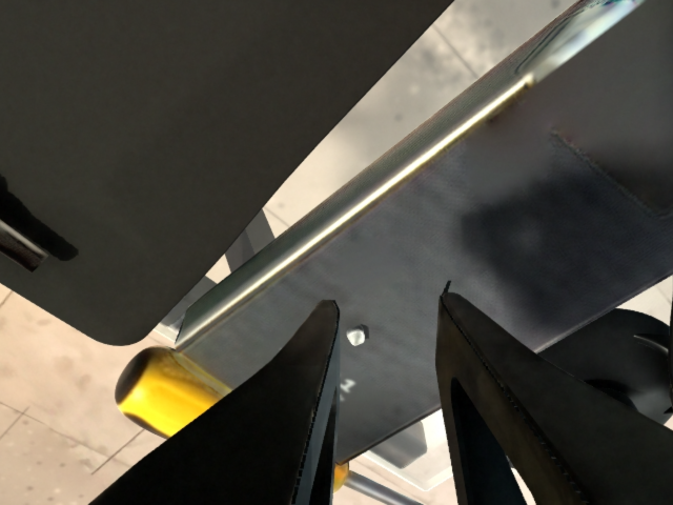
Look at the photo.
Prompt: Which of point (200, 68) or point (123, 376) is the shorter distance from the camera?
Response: point (200, 68)

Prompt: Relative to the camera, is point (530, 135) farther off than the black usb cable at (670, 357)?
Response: No.

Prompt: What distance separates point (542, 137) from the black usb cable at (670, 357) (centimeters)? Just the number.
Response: 12.3

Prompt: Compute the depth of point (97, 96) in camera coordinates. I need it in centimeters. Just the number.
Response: 16.7

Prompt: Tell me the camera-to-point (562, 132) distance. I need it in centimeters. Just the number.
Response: 14.7

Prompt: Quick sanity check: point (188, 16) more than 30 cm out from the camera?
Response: No.

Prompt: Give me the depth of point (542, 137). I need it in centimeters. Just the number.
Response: 14.8

